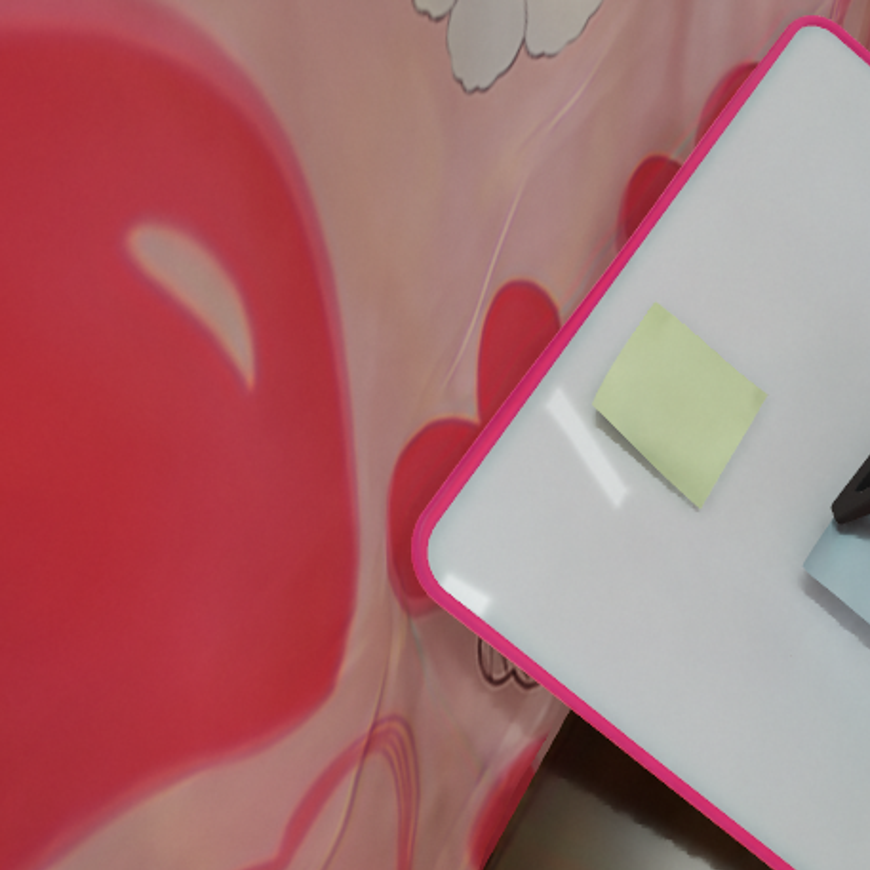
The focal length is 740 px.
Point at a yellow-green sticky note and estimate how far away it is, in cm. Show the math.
Pixel: (703, 414)
Opposite edges: (618, 354), (734, 452)
Apparent span = sqrt((734 - 618)^2 + (452 - 354)^2) = 152 px
True span ≈ 7.6 cm
Distance from the camera = focal length * true span / apparent span = 740 * 7.6 / 152 = 37.0 cm
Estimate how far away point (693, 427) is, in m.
0.363
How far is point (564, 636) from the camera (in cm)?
33.0
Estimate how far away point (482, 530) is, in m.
0.331
